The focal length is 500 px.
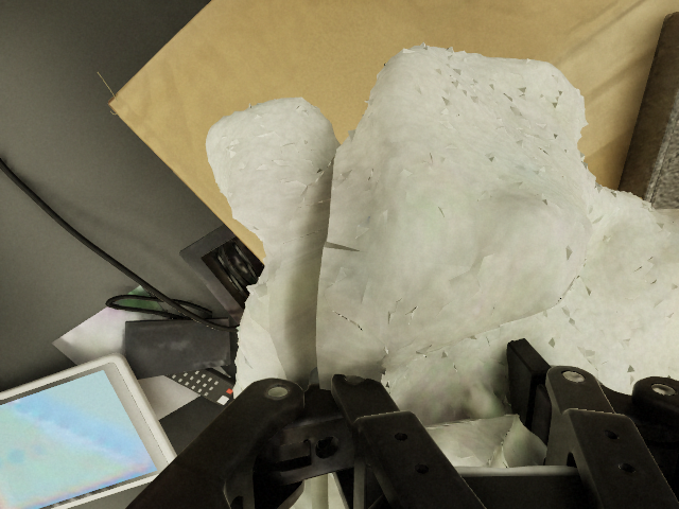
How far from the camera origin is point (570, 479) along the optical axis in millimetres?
89

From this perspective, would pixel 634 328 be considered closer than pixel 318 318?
No

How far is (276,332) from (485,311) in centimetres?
5.0

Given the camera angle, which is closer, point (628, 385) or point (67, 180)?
point (628, 385)

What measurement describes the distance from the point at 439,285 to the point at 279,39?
0.727ft

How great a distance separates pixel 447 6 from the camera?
0.279 meters

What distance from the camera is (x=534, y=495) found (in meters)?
0.085

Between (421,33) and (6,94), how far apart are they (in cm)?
46.0

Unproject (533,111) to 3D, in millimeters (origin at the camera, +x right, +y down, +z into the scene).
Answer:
(63, -47, 162)

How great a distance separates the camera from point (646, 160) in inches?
12.14

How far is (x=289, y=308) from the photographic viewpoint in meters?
0.127

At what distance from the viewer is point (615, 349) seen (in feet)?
0.519

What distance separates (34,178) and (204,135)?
1.214 ft

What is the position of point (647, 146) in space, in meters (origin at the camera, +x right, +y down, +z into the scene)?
(0.191, -0.067, 0.307)

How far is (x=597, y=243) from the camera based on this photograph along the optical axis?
6.50 inches

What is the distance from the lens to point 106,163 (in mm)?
558

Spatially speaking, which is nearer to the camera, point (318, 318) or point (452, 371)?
point (318, 318)

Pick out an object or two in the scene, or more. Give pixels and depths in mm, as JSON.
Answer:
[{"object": "remote control", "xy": [223, 387], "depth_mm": 693}, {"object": "black cable", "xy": [178, 308], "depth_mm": 604}]
